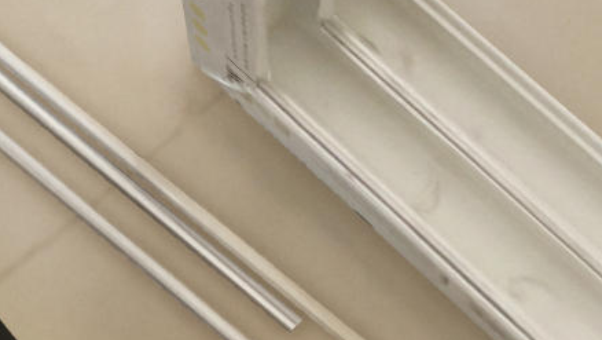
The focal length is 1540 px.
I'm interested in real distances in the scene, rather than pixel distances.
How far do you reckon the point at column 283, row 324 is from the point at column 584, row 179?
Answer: About 0.160 m.
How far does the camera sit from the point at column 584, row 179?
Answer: About 0.753 m.
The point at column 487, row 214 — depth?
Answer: About 0.748 m.
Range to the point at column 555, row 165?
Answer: About 0.755 m.
